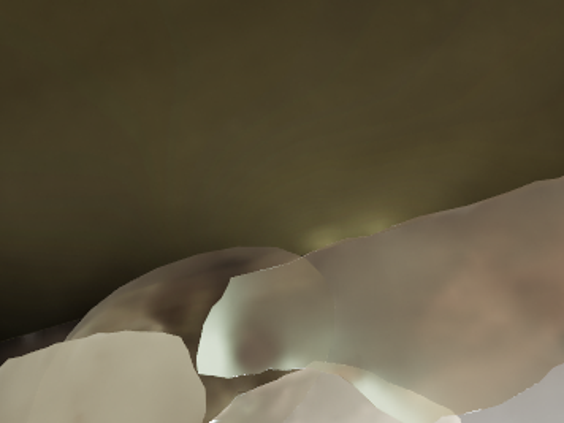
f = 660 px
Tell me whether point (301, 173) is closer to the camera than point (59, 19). no
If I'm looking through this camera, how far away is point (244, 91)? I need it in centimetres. 24.4 cm
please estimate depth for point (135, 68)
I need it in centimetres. 23.0 cm
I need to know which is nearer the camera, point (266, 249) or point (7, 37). point (7, 37)
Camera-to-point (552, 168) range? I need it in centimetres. 29.5 cm
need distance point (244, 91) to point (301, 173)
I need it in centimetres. 4.9 cm
